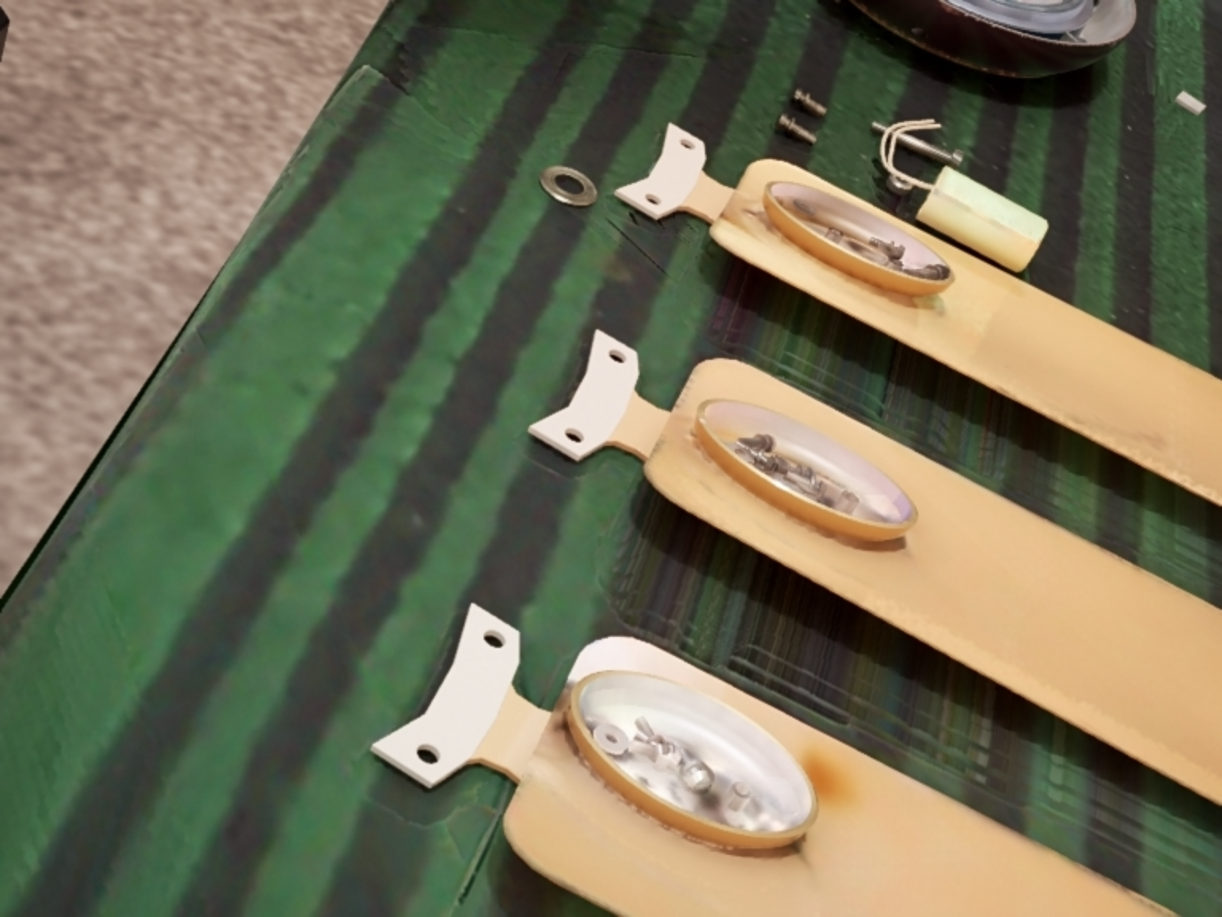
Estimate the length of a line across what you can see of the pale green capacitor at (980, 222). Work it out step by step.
Real size: about 2.6 cm
Opposite edges: (968, 246), (996, 194)
Size in pixels = sqrt((996 - 968)^2 + (246 - 194)^2) = 59 px
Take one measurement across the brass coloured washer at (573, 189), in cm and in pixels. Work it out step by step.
Real size: about 2.5 cm
Opposite edges: (541, 173), (594, 200)
Size in pixels = sqrt((594 - 541)^2 + (200 - 173)^2) = 59 px
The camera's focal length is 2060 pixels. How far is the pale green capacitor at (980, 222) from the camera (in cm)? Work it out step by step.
Distance = focal length * real size / size in pixels = 2060 * 2.6 / 59 = 90.8 cm
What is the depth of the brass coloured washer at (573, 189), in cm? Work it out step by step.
Distance = focal length * real size / size in pixels = 2060 * 2.5 / 59 = 87.3 cm
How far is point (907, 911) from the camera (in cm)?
61.8
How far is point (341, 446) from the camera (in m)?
0.682
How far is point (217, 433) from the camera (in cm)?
66.4
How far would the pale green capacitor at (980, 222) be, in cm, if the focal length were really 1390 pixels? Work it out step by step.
Distance = focal length * real size / size in pixels = 1390 * 2.6 / 59 = 61.3 cm
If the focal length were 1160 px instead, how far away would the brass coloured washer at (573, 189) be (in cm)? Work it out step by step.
Distance = focal length * real size / size in pixels = 1160 * 2.5 / 59 = 49.2 cm
